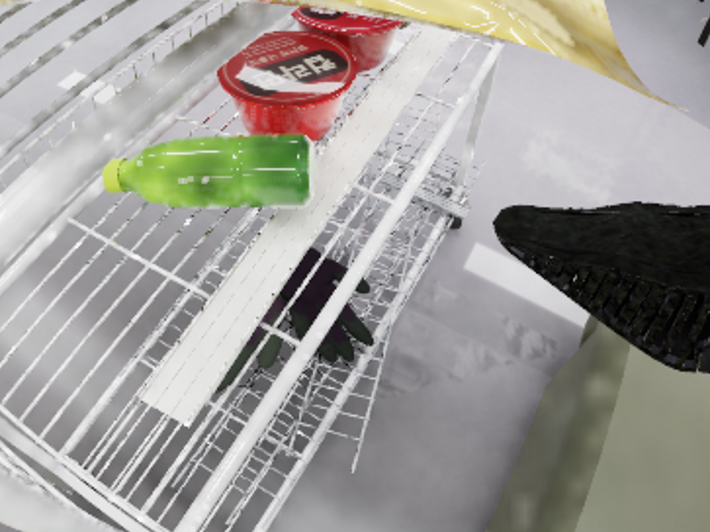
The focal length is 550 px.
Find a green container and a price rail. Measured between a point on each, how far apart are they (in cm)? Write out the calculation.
Green container: pixel (280, 159), depth ≈ 40.8 cm
Price rail: pixel (202, 360), depth ≈ 37.0 cm
Offset in the image plane ≈ 15.5 cm
Depth offset = 40.8 - 37.0 = 3.8 cm
Distance = sqrt(offset in the image plane^2 + depth offset^2) = sqrt(15.5^2 + 3.8^2) = 16.0 cm
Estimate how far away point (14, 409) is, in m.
0.70
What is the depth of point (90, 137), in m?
0.12
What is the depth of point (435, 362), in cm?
78.8
